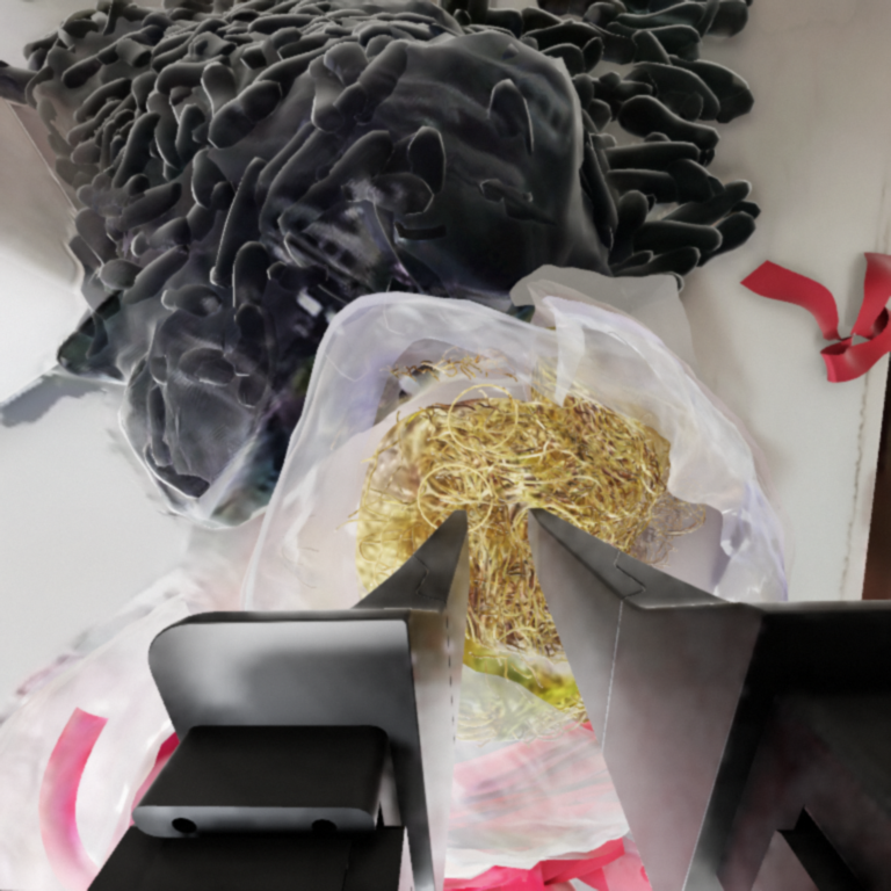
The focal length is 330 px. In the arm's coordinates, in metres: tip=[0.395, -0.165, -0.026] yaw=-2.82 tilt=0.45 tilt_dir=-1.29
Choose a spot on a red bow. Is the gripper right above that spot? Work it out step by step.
Red bow: pixel (789, 282)
Where the gripper would land: (487, 517)
Offset right in the picture ≈ 0.198 m
Offset up in the picture ≈ 0.132 m
Picture right, in the arm's axes = (cos(yaw), sin(yaw)) = (cos(-2.82), sin(-2.82)) = (-0.949, -0.316)
Picture up, in the arm's axes = (-sin(yaw), cos(yaw)) = (0.316, -0.949)
Move = offset right · picture right + offset up · picture up = 0.198 · (-0.949, -0.316) + 0.132 · (0.316, -0.949) = (-0.146, -0.188) m
Goal = tip + move = (0.395, -0.165) + (-0.146, -0.188) = (0.249, -0.353) m
Distance to move = √((-0.146)² + (-0.188)²) = 0.238 m
Lined up (within 0.02 m)? 0.238 ≥ 0.02, so no
